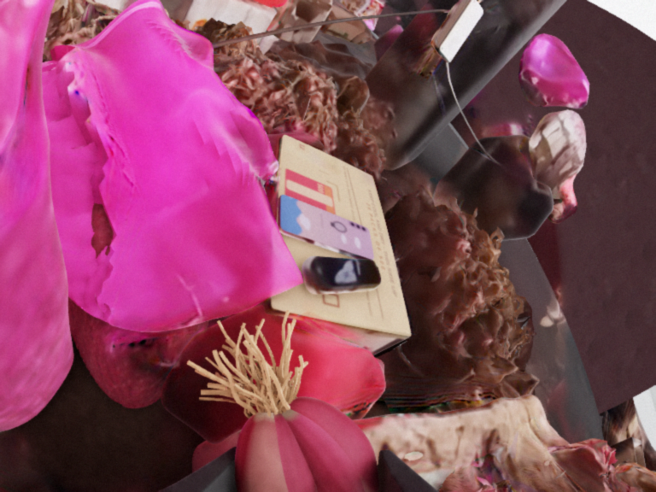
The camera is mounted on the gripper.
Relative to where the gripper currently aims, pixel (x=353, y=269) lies 3.9 cm to the right and 0.2 cm up.
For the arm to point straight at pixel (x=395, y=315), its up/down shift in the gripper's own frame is 7.3 cm down.
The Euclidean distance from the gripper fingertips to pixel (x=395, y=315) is 39.8 cm.
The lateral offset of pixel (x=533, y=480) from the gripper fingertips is 19.2 cm to the right.
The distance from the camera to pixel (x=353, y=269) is 42.7 cm.
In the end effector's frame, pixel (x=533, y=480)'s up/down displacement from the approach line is 15.8 cm down.
